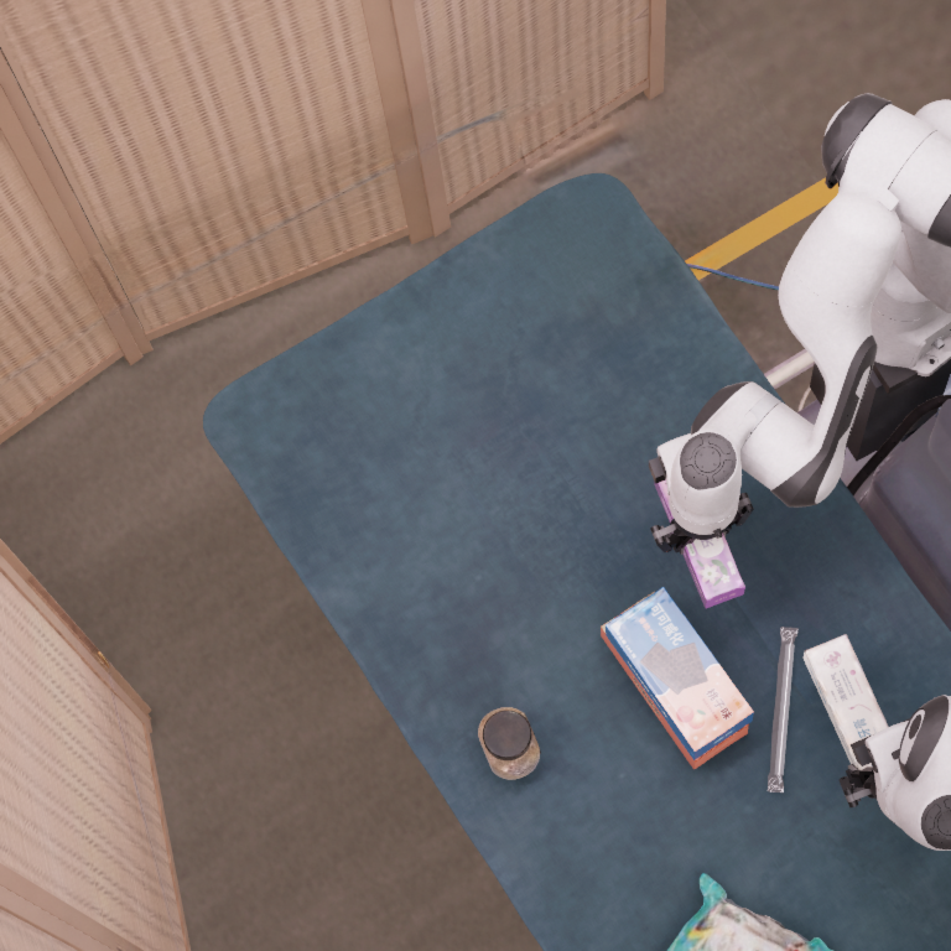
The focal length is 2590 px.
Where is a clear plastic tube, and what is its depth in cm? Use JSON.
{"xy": [778, 723], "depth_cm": 350.8}
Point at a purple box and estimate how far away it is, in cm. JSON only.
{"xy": [720, 575], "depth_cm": 341.7}
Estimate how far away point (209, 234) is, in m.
4.22
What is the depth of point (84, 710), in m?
3.71
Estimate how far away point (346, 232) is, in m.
4.42
